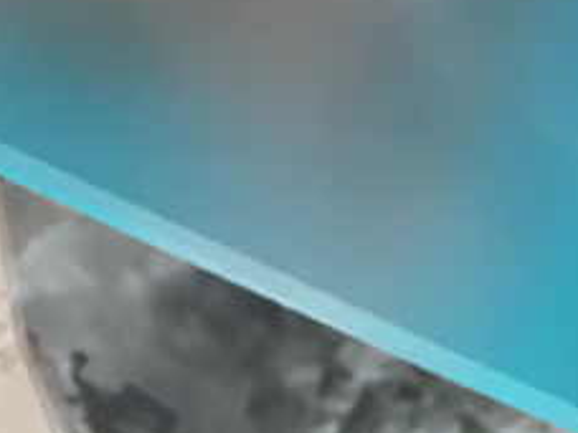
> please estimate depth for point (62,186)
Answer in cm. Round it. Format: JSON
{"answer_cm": 12}
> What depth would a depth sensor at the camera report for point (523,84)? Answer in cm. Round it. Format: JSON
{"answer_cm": 12}
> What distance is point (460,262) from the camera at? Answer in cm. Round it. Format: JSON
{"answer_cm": 12}
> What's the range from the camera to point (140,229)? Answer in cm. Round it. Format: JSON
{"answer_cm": 12}
